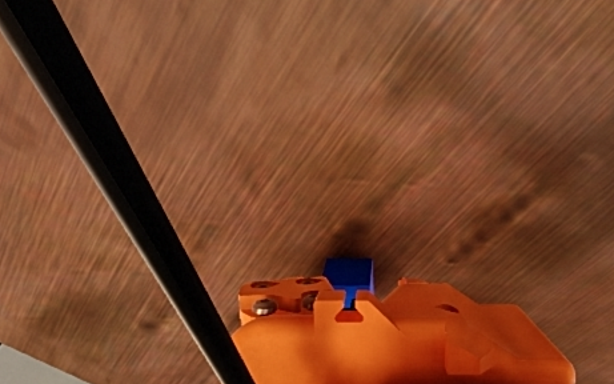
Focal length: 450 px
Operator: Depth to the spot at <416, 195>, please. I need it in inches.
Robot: Somewhere near 6.6 in.
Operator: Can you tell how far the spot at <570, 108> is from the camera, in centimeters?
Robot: Looks like 14.3 cm.
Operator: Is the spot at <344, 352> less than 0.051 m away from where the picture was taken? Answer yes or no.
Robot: No
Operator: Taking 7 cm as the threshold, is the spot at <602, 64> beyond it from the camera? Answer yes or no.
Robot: Yes
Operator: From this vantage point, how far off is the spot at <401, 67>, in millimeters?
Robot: It's 149 mm away.
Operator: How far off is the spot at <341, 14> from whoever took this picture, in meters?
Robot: 0.146 m or so.
